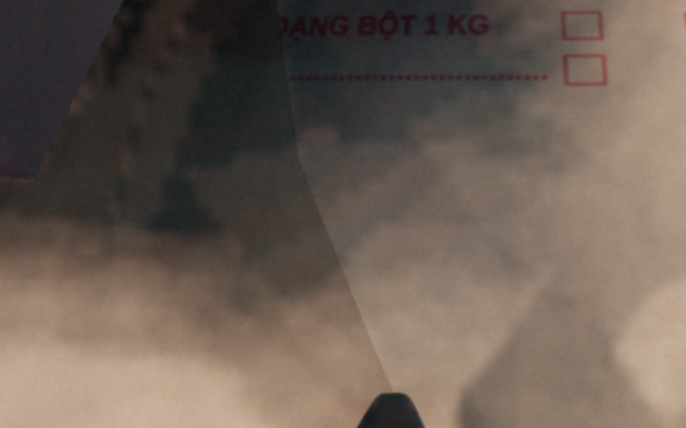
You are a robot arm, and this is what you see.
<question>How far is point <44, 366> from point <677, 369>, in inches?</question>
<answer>They're about 4.0 inches apart.</answer>
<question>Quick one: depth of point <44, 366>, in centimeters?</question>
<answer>Approximately 13.8 centimeters.</answer>
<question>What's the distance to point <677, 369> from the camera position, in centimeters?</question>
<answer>It's about 12.6 centimeters away.</answer>
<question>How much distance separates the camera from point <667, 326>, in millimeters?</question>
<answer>Point <667, 326> sits about 131 millimeters away.</answer>
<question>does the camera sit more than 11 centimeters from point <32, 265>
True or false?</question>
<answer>True</answer>
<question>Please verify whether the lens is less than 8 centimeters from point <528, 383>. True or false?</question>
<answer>False</answer>
